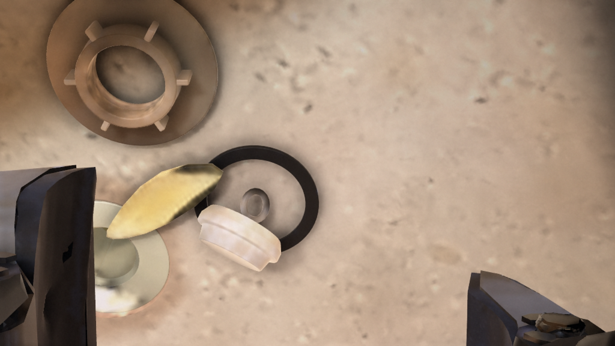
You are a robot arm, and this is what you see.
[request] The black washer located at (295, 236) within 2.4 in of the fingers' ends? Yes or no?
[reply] No
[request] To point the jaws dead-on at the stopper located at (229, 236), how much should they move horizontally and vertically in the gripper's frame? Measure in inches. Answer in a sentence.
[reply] The sideways and vertical offset from the gripper's axis to the stopper located at (229, 236) is 1.0 in to the left and 0.8 in down.
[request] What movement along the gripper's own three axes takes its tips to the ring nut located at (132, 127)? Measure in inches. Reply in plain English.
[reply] About 2.3 in to the left, 0.7 in up and 4.8 in forward.
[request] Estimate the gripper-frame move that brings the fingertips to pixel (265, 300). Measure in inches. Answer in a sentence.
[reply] In the gripper's own frame, the offset from the fingertips to pixel (265, 300) is 0.6 in to the left, 2.4 in down and 6.3 in forward.
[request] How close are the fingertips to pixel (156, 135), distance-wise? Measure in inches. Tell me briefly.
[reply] 5.7 in.
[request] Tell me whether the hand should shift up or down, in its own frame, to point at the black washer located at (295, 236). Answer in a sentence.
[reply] In the gripper's own frame, the vertical direction toward the black washer located at (295, 236) is down.
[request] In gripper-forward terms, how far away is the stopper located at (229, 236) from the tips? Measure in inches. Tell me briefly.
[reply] 4.7 in along the approach axis.
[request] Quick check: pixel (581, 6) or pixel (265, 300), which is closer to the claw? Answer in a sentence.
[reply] Pixel (581, 6) is nearer.
